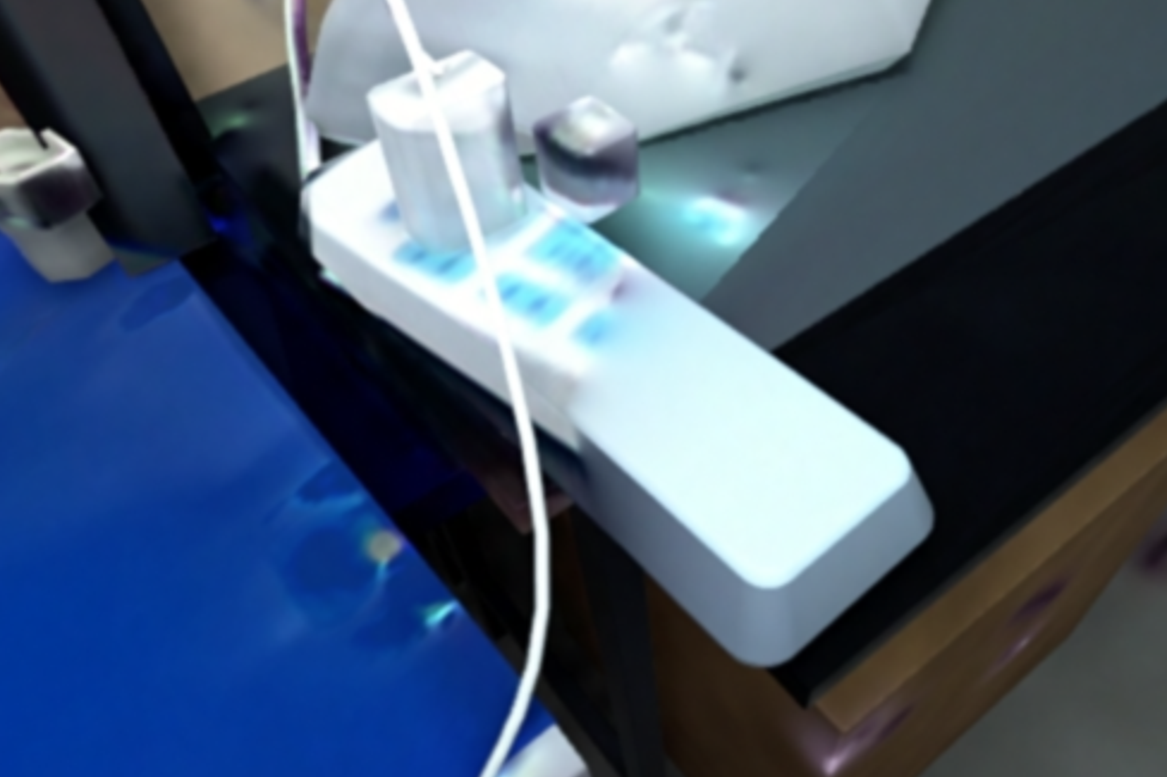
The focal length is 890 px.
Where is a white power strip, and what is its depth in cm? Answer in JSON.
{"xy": [740, 543], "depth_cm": 25.9}
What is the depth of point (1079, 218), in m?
0.40
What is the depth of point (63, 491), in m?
0.33
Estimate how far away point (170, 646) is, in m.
0.29
